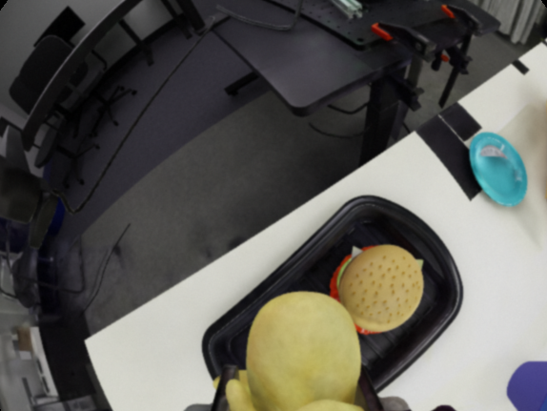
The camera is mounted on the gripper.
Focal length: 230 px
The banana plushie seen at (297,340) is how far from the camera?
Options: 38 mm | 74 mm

74 mm

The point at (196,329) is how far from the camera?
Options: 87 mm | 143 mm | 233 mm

233 mm

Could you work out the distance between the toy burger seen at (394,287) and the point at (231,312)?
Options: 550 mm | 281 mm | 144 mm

144 mm

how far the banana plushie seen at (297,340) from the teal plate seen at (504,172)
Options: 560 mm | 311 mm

311 mm

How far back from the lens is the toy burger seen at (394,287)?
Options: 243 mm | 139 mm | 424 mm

139 mm

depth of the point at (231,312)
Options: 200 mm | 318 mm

200 mm

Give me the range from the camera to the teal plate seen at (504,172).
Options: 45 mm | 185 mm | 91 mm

185 mm

